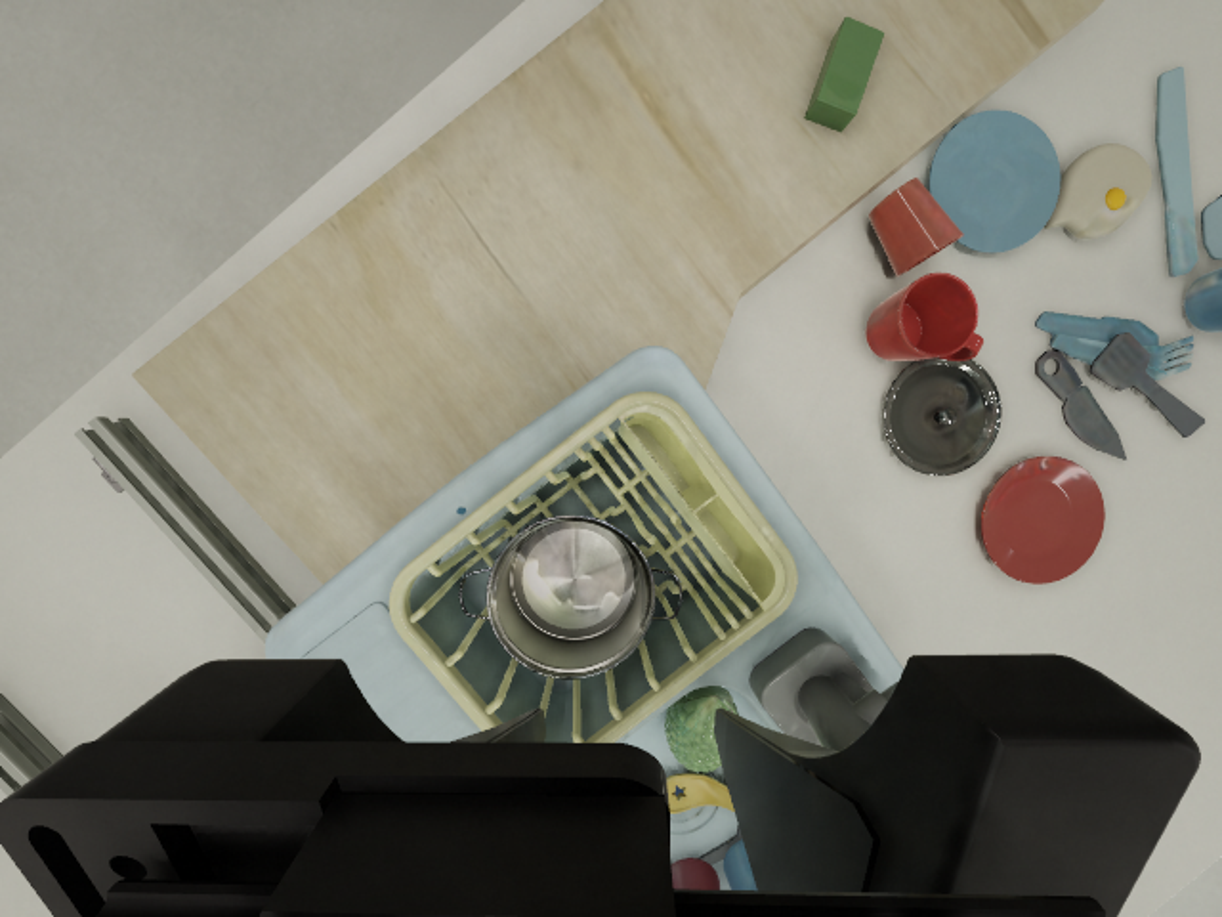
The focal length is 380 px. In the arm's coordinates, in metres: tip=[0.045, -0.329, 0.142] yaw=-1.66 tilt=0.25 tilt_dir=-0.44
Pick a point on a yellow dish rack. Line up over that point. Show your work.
Yellow dish rack: at (697, 490)
Going straight down, the gripper lands at: (612, 588)
Offset right in the picture ≈ 0.050 m
Offset up in the picture ≈ 0.070 m
Picture right, in the arm's axes = (cos(yaw), sin(yaw)) = (cos(-1.66), sin(-1.66)) = (-0.089, -0.996)
Picture up, in the arm's axes = (-sin(yaw), cos(yaw)) = (0.996, -0.089)
Move = offset right × picture right + offset up × picture up = 0.050 × (-0.089, -0.996) + 0.070 × (0.996, -0.089) = (0.065, -0.056) m
New position = tip + move = (0.045, -0.329) + (0.065, -0.056) = (0.110, -0.385) m
Distance to move = √(0.065² + (-0.056)²) = 0.086 m
Lined up already (within 0.02 m)? 0.086 ≥ 0.02, so no
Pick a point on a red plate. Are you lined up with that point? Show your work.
Red plate: at (1056, 501)
Going straight down, the gripper lands at: (612, 588)
Offset right in the picture ≈ 0.370 m
Offset up in the picture ≈ 0.039 m
Picture right, in the arm's axes = (cos(yaw), sin(yaw)) = (cos(-1.66), sin(-1.66)) = (-0.089, -0.996)
Picture up, in the arm's axes = (-sin(yaw), cos(yaw)) = (0.996, -0.089)
Move = offset right × picture right + offset up × picture up = 0.370 × (-0.089, -0.996) + 0.039 × (0.996, -0.089) = (0.006, -0.372) m
New position = tip + move = (0.045, -0.329) + (0.006, -0.372) = (0.051, -0.701) m
Distance to move = √(0.006² + (-0.372)²) = 0.372 m
Lined up (within 0.02 m)? 0.372 ≥ 0.02, so no
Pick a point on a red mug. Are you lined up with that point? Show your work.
Red mug: at (934, 308)
Going straight down, the gripper lands at: (612, 588)
Offset right in the picture ≈ 0.250 m
Offset up in the picture ≈ 0.192 m
Picture right, in the arm's axes = (cos(yaw), sin(yaw)) = (cos(-1.66), sin(-1.66)) = (-0.089, -0.996)
Picture up, in the arm's axes = (-sin(yaw), cos(yaw)) = (0.996, -0.089)
Move = offset right × picture right + offset up × picture up = 0.250 × (-0.089, -0.996) + 0.192 × (0.996, -0.089) = (0.169, -0.266) m
New position = tip + move = (0.045, -0.329) + (0.169, -0.266) = (0.214, -0.595) m
Distance to move = √(0.169² + (-0.266)²) = 0.315 m
Lined up (within 0.02 m)? 0.315 ≥ 0.02, so no
